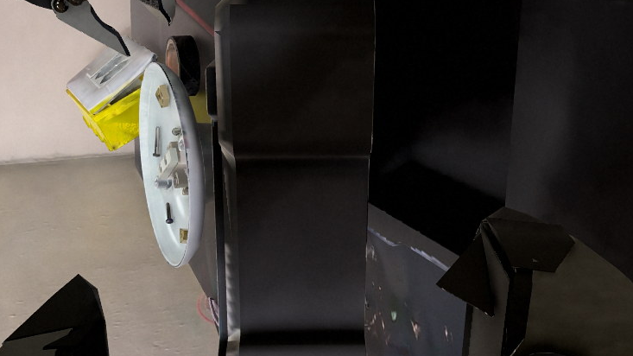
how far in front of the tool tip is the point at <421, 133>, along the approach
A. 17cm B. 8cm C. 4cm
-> A
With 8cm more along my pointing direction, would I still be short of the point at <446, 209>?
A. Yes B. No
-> A
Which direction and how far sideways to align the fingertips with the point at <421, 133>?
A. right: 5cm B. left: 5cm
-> A
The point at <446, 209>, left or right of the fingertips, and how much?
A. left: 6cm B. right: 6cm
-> B
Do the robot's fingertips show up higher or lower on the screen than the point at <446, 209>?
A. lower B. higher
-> A
